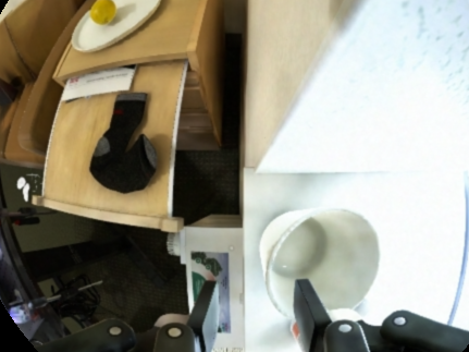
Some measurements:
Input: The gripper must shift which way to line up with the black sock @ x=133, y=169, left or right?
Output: left
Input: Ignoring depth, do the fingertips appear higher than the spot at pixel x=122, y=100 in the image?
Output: no
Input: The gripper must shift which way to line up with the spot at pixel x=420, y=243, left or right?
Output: right
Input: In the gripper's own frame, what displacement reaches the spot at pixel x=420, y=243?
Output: right by 27.8 centimetres, down by 5.8 centimetres, forward by 14.2 centimetres
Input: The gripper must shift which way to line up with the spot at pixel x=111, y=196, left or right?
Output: left
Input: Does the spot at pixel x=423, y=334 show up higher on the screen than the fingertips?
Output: no
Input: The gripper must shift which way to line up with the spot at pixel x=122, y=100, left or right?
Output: left
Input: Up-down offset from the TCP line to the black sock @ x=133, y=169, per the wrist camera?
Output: up by 7.0 centimetres
